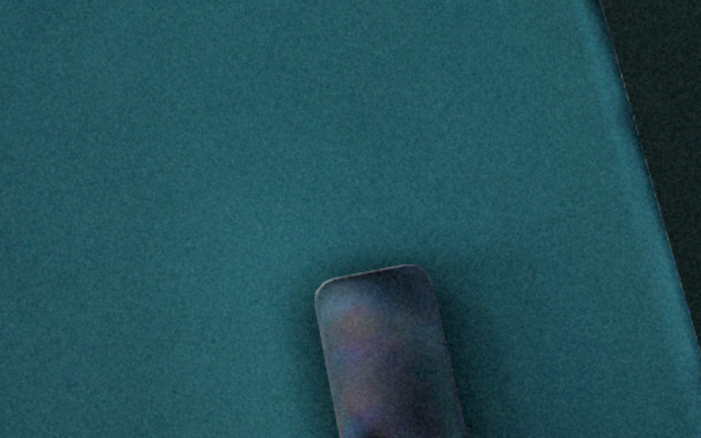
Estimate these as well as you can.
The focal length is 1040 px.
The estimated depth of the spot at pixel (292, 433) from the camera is 13.1 centimetres.
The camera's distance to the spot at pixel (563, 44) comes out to 14.8 centimetres.
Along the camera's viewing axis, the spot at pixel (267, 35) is 14.9 centimetres out.
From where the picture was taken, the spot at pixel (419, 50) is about 14.8 centimetres away.
